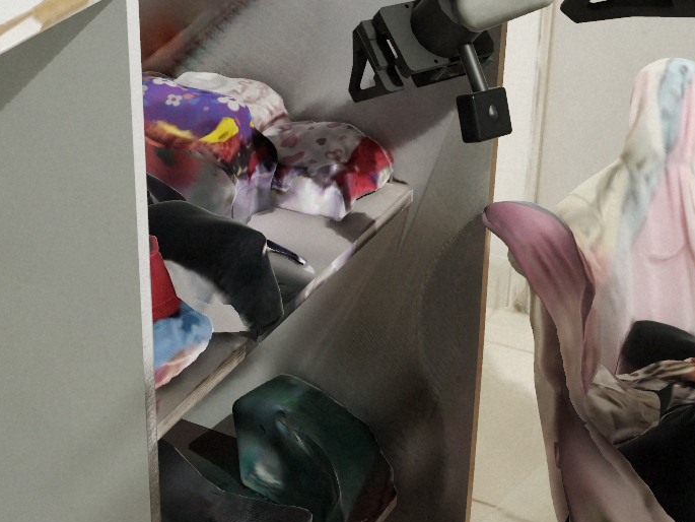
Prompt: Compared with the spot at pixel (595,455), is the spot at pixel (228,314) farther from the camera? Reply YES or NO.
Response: NO

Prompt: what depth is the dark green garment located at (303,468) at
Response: 170 centimetres

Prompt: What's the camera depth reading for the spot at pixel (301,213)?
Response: 152 centimetres

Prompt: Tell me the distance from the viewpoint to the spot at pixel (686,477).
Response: 153 centimetres

